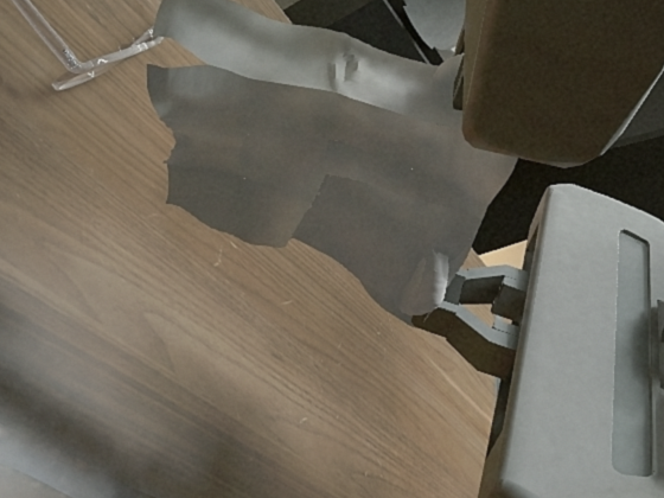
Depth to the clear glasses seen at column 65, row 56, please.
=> 369 millimeters
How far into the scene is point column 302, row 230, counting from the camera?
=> 309 millimeters
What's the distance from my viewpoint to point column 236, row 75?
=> 258 millimeters
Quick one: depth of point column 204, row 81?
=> 257 millimeters
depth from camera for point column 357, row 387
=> 569 millimeters
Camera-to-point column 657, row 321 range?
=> 296 millimeters
